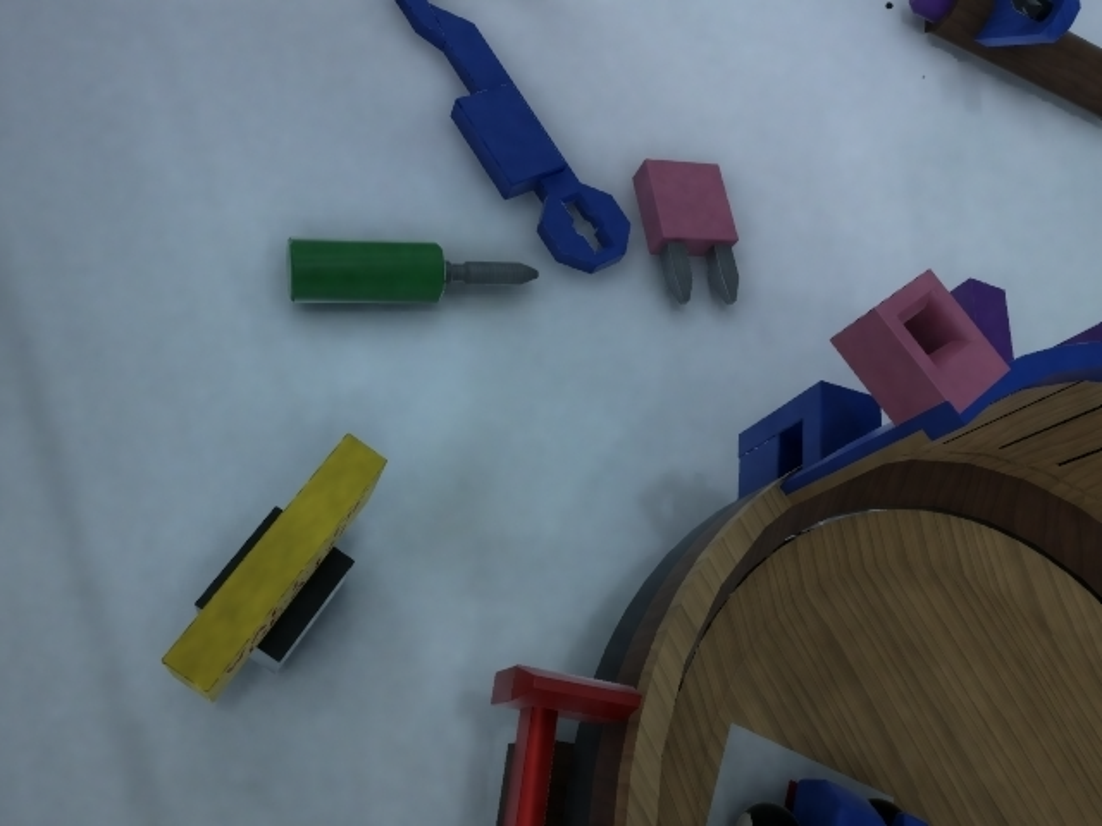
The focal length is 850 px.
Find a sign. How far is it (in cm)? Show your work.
Pixel: (240, 610)
Edge pixels: (195, 691), (375, 452)
Span in the image = √((375 − 195)² + (691 − 452)²) = 299 px
Real span ≈ 5.4 cm
Distance from the camera = focal length × real span / span in the image = 850 × 5.4 / 299 = 15.4 cm
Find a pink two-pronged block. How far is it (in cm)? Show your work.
Pixel: (681, 193)
Edge pixels: (647, 241), (733, 221)
Span in the image = √((733 − 647)² + (241 − 221)²) = 88 px
Real span ≈ 3.1 cm
Distance from the camera = focal length × real span / span in the image = 850 × 3.1 / 88 = 29.9 cm
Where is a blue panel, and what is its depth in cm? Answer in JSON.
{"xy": [906, 358], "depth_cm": 14.4}
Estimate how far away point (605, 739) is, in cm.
17.0
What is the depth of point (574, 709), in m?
0.16
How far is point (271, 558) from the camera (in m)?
0.16
